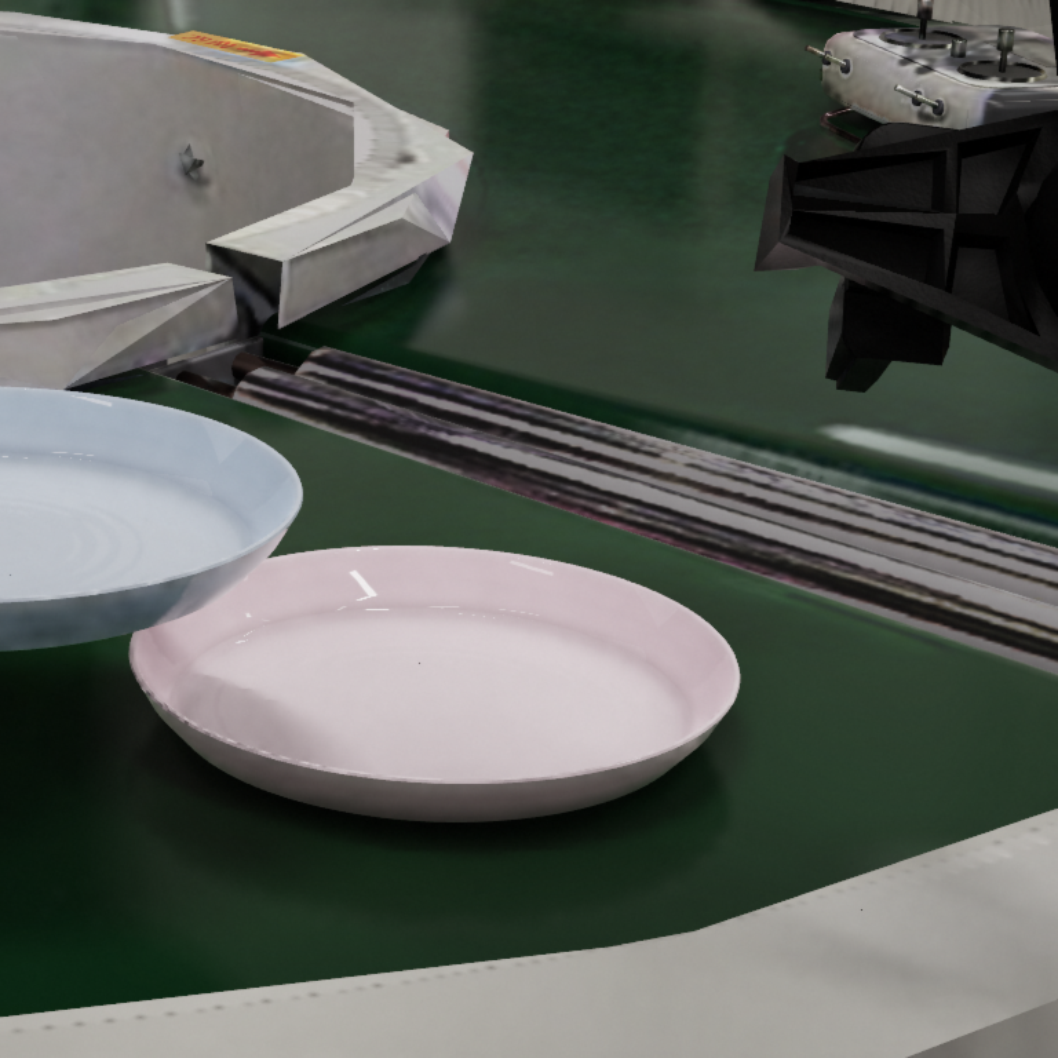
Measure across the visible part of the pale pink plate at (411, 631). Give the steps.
Physical size ~ 17.6 cm
Edges: (139, 683), (739, 683)
Size in the image = 739 - 139 = 600 px
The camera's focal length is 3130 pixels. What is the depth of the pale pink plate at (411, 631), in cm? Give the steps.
Distance = focal length * physical size / size in the image = 3130 * 17.6 / 600 = 91.8 cm
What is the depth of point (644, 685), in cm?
95.0
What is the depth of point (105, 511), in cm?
87.5
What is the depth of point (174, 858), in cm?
83.6
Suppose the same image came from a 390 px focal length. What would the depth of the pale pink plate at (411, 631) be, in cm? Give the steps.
Distance = focal length * physical size / size in the image = 390 * 17.6 / 600 = 11.4 cm
